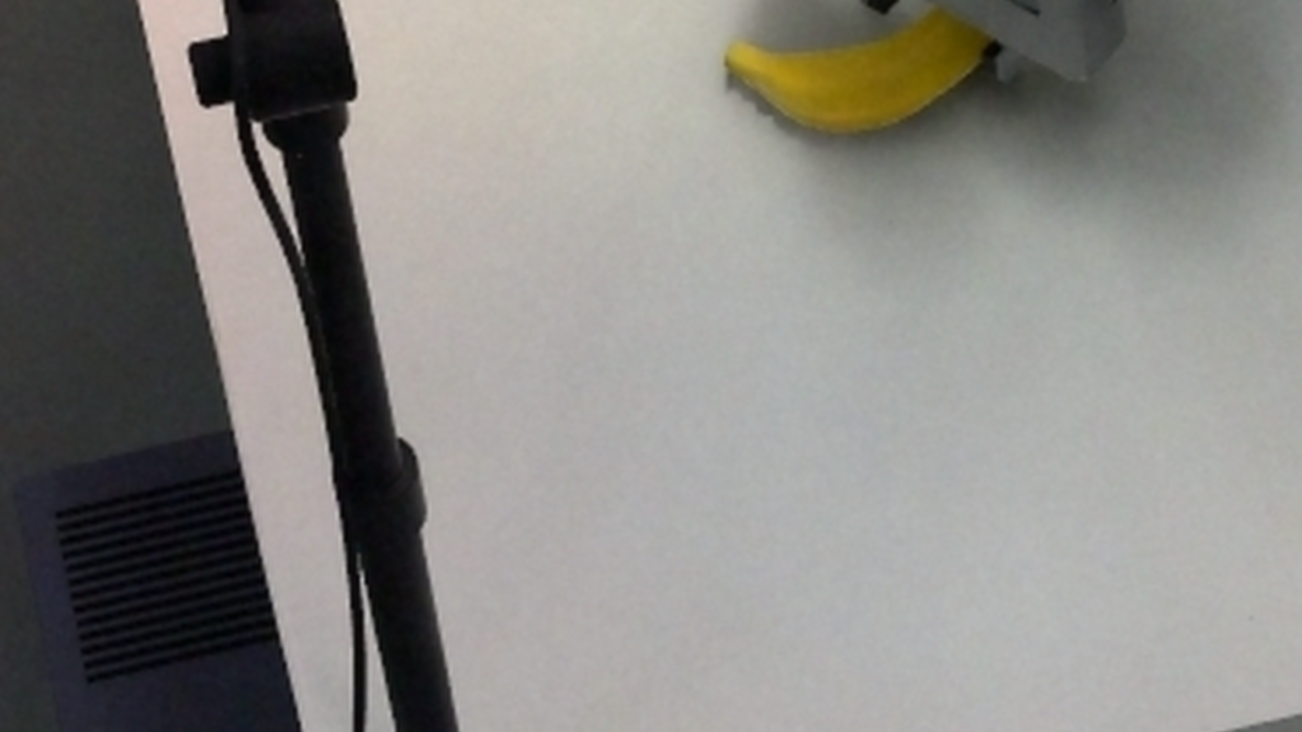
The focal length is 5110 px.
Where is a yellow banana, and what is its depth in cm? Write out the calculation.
Location: (845, 82)
Edge pixels: (759, 93), (979, 54)
Size in the image = sqrt((979 - 759)^2 + (93 - 54)^2) = 223 px
True size ≈ 11.2 cm
Distance from the camera = focal length * true size / size in the image = 5110 * 11.2 / 223 = 256.6 cm
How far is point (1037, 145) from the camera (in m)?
2.549
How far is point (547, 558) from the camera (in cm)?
241.7
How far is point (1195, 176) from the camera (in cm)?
253.6
